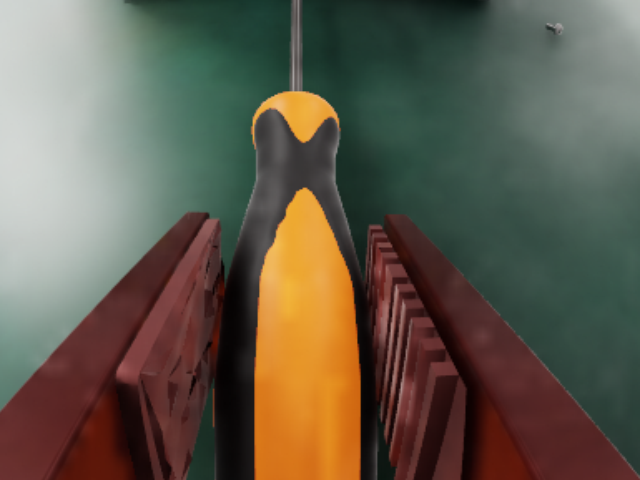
Between point (428, 75) and point (496, 392), how far is it, in centimeters? Return JSON. Answer: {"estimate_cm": 12.5}
What's the spatial distance between point (619, 416) and point (620, 14), in centimeters? Return JSON. Answer: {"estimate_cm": 19.3}
Depth of point (624, 346) from the viewer, in centimeters? Return JSON. Answer: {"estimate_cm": 9.4}
Need to know how much deeper point (620, 14) is than point (195, 249). [centimeters] Return JSON. Answer: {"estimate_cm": 11.6}
